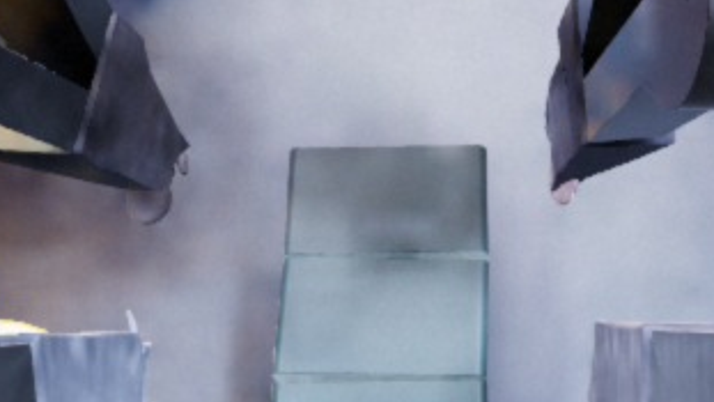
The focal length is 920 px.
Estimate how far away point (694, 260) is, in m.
0.20
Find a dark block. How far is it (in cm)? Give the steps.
Position in the image: (453, 207)
Edges: (287, 198), (488, 203)
Apparent size = sqrt((488 - 287)^2 + (203 - 198)^2) = 201 px
True size ≈ 3.7 cm
Depth = focal length * true size / apparent size = 920 * 3.7 / 201 = 16.9 cm
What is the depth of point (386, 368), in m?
0.16
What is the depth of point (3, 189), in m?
0.21
